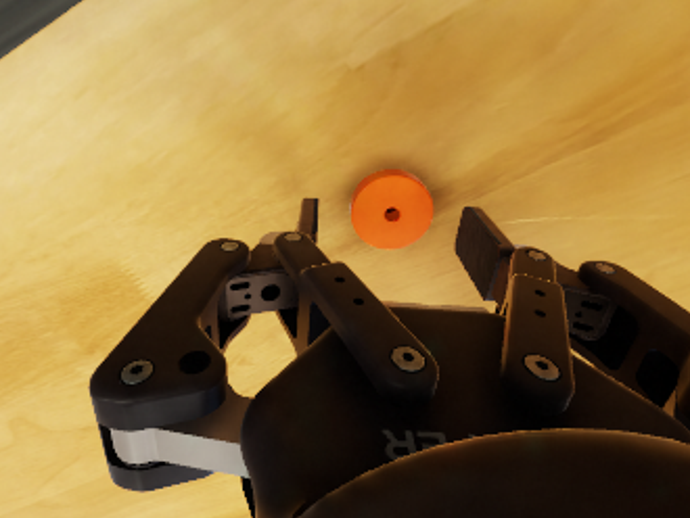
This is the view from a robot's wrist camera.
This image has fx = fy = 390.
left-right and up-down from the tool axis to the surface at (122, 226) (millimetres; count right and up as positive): -124, -11
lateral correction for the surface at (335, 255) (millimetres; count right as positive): -22
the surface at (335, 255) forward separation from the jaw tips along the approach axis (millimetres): 11
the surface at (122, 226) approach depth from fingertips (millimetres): 12
